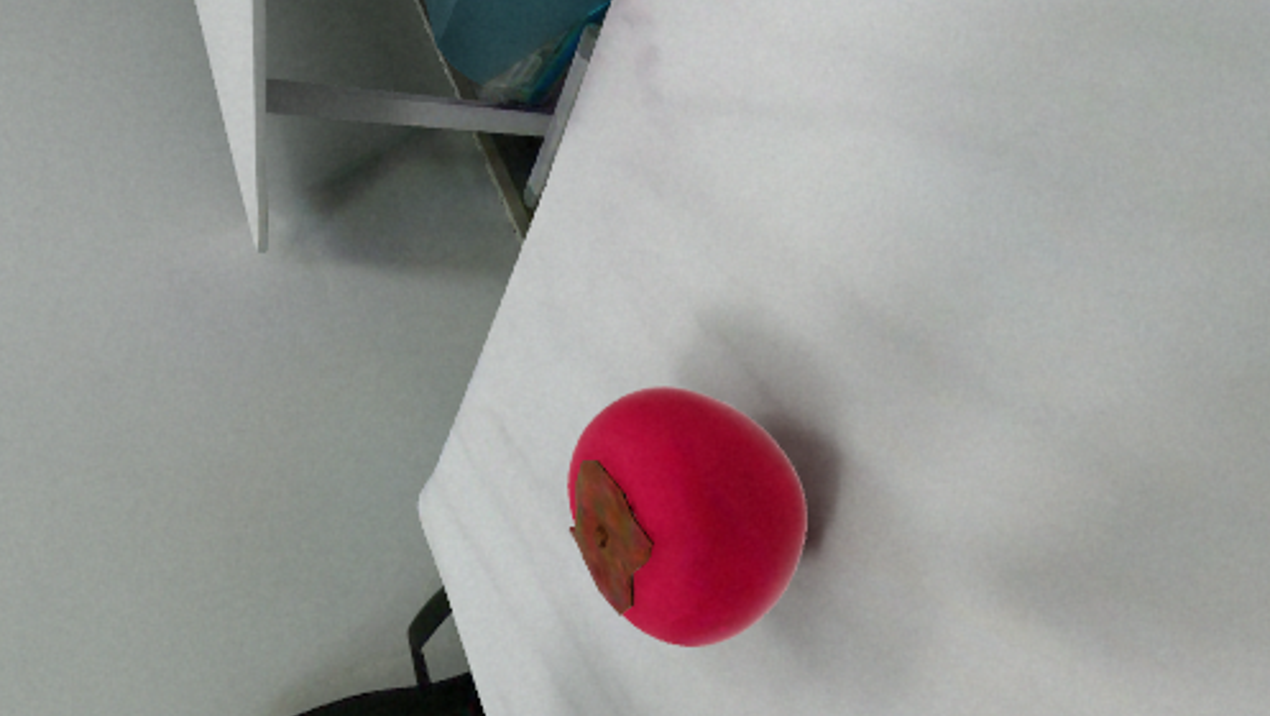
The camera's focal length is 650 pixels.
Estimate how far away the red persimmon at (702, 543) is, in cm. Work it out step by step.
True span ≈ 7.8 cm
Endpoints: (628, 393), (746, 630)
Apparent span = √((746 − 628)² + (630 − 393)²) = 265 px
Depth = focal length × true span / apparent span = 650 × 7.8 / 265 = 19.1 cm
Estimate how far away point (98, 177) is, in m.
1.45
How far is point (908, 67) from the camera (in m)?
0.17
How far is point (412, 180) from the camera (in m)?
1.83
